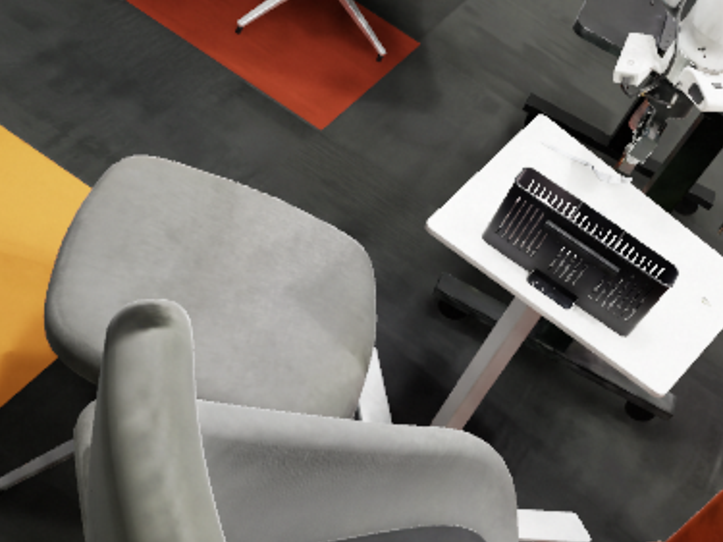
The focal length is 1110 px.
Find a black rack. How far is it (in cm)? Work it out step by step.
Pixel: (629, 301)
Opposite edges: (507, 194), (659, 300)
Apparent size = √((659 - 507)² + (300 - 194)²) = 185 px
True size ≈ 25.4 cm
Distance from the camera = focal length × true size / apparent size = 1110 × 25.4 / 185 = 152.4 cm
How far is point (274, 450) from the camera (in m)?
1.37
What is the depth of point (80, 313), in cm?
155.4
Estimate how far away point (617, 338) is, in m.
1.57
